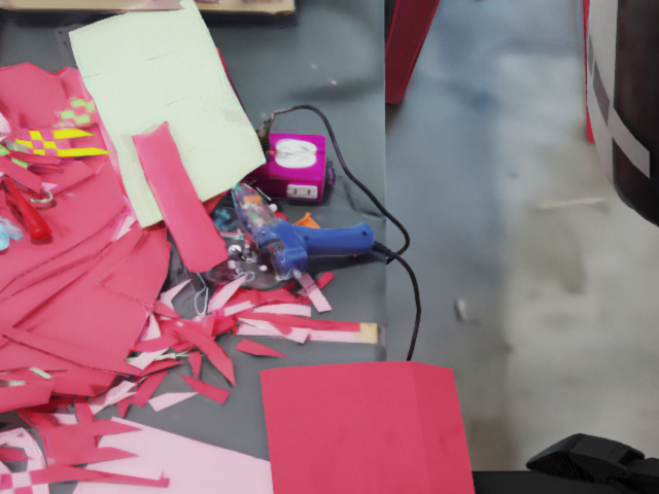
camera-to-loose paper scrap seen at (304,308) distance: 5.6 feet.
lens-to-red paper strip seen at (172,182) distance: 5.8 feet.
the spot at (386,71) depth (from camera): 9.8 feet.
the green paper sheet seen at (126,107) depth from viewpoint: 6.1 feet.
